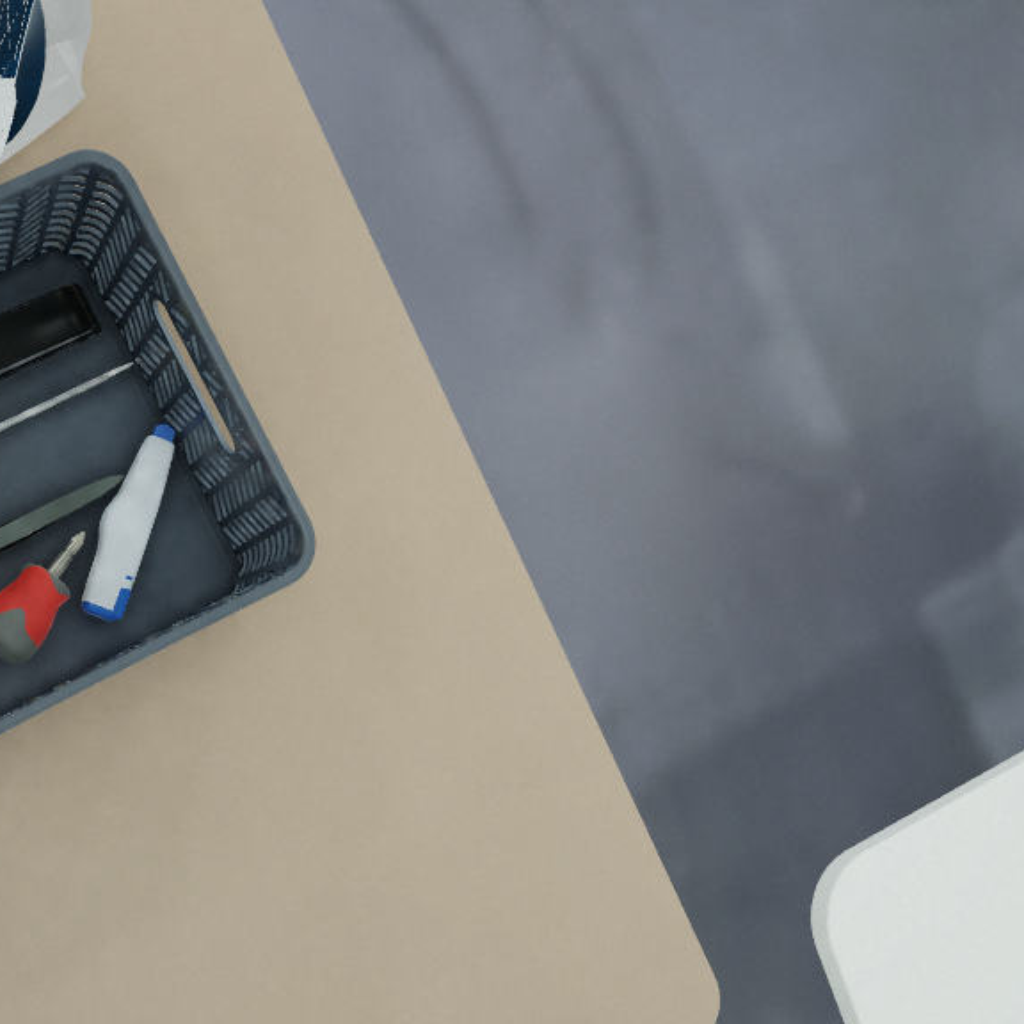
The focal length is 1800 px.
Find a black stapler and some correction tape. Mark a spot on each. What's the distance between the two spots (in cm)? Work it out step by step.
Black stapler: at (25, 335), depth ≈ 90.9 cm
Correction tape: at (139, 504), depth ≈ 94.5 cm
Gap in the image plane ≈ 10.0 cm
Depth gap = 94.5 - 90.9 = 3.6 cm
Distance = √(gap in the image plane² + depth gap²) = √(10.0² + 3.6²) = 10.6 cm
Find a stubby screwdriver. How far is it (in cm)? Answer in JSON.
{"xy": [15, 607], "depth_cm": 89.9}
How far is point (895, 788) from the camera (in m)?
2.13
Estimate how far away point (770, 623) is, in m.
2.10
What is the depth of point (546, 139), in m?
2.08
